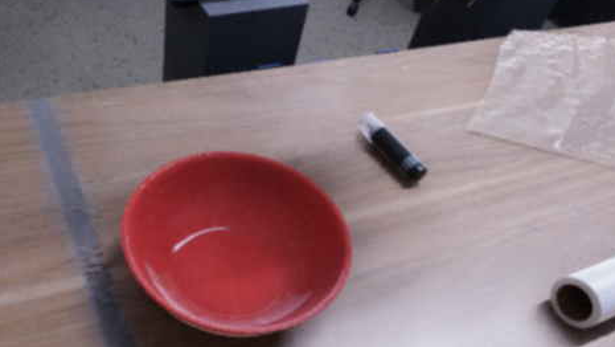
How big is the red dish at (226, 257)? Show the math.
True size ≈ 16.1 cm
Edges: (121, 243), (351, 243)
Size in pixels = 351 - 121 = 230 px
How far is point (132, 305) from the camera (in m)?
0.409
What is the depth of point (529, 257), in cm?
48.9
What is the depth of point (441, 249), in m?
0.481
